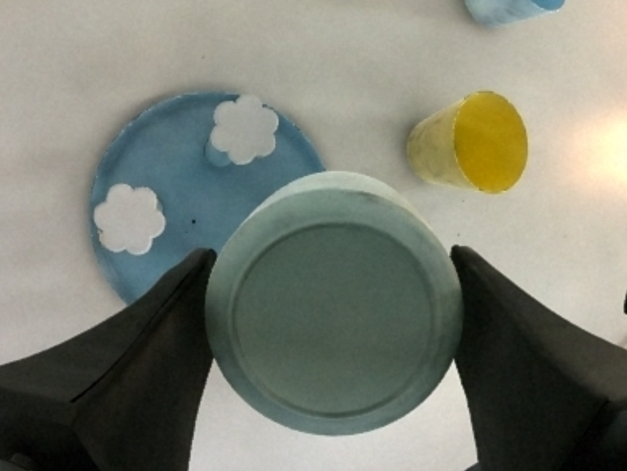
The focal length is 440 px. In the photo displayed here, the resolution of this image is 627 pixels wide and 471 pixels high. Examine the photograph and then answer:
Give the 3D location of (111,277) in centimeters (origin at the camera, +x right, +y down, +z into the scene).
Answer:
(-14.6, 3.3, 29.8)

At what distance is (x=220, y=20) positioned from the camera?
0.311 m

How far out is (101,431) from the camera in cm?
5.1

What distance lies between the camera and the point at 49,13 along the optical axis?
0.269 m

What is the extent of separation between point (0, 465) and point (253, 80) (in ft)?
1.041

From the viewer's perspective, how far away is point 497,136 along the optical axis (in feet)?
1.094

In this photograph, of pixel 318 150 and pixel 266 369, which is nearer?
pixel 266 369

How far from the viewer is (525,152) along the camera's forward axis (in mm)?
309

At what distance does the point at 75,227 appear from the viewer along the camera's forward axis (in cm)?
29.4

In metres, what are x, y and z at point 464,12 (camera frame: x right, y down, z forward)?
(0.149, -0.216, 0.376)

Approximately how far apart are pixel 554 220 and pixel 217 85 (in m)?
0.368

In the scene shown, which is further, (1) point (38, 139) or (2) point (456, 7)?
(2) point (456, 7)

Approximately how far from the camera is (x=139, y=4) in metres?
0.290

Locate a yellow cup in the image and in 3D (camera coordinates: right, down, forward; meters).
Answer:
(497, 142), at (0.152, -0.074, 0.336)

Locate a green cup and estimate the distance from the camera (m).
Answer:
(313, 303), 0.091 m

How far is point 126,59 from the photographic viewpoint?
0.293 metres

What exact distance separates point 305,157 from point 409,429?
0.902ft

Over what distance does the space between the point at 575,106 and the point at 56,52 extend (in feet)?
1.721

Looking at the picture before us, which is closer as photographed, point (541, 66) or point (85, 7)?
point (85, 7)
